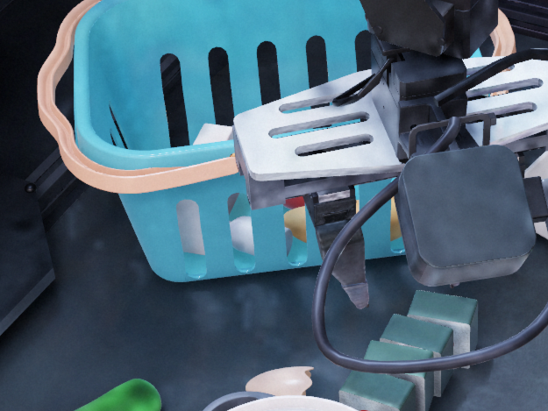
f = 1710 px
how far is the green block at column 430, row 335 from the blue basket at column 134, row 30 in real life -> roughly 290 mm
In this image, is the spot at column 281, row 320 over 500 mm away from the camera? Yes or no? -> yes
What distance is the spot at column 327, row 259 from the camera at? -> roughly 672 mm
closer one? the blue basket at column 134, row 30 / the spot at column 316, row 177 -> the spot at column 316, row 177
